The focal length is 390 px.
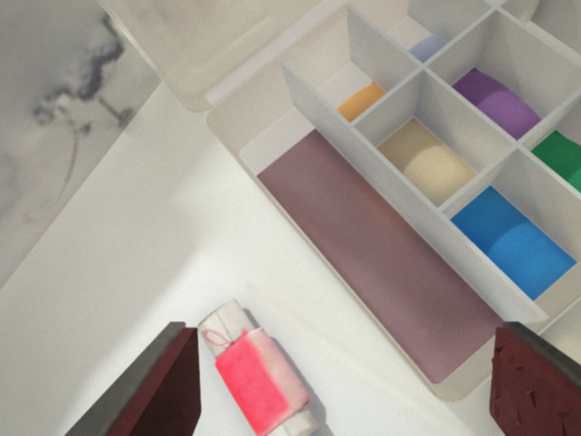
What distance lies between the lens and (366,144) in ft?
0.41

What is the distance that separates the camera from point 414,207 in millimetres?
126

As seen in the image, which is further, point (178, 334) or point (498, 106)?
point (498, 106)

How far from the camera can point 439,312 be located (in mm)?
124

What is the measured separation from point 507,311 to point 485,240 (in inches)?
0.92

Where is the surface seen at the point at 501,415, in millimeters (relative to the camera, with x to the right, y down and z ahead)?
(45, 42, 80)

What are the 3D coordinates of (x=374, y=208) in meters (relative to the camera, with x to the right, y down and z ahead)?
(0.030, -0.003, 0.137)

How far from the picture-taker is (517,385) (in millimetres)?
75

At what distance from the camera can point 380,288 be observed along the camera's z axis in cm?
12.9

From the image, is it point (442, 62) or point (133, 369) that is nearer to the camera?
point (133, 369)

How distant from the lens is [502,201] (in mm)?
131

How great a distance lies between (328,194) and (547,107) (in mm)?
86

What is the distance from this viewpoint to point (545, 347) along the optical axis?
0.07 meters

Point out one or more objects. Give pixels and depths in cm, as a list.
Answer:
- pink thread spool [256,387]: 12.7 cm

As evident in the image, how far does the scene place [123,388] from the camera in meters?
0.06

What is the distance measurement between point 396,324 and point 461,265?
0.095 ft

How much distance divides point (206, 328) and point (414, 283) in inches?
2.90
